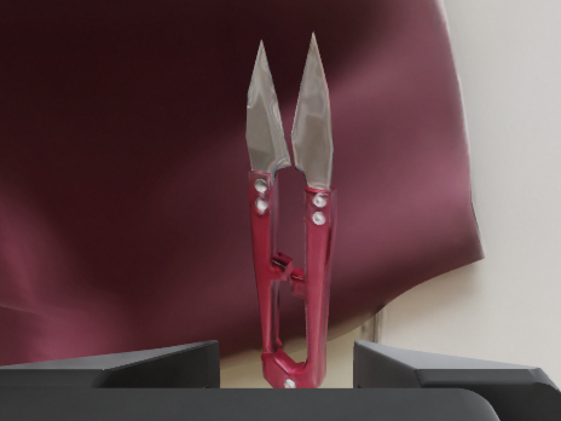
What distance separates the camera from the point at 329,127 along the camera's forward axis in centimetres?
14.5

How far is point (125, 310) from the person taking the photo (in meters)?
0.200

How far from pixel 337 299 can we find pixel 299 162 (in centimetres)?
4.3

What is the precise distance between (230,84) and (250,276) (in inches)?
2.25

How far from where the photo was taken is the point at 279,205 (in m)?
0.165

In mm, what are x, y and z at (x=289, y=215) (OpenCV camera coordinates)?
(3, 2, 165)

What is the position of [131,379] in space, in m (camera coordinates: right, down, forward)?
(-0.022, 0.025, 0.088)

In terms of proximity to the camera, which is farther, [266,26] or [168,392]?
[266,26]

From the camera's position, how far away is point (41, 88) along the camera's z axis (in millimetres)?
148

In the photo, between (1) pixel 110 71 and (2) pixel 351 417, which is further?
(1) pixel 110 71

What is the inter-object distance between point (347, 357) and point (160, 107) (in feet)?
0.311

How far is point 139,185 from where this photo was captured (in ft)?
0.545

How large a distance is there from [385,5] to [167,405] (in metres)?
0.106

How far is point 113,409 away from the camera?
0.238ft

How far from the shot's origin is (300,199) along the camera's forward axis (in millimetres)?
162

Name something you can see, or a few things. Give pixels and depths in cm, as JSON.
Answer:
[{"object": "red handled thread snips", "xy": [317, 277], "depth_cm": 15.9}]

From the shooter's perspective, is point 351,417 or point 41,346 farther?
point 41,346

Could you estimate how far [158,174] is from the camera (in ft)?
0.538
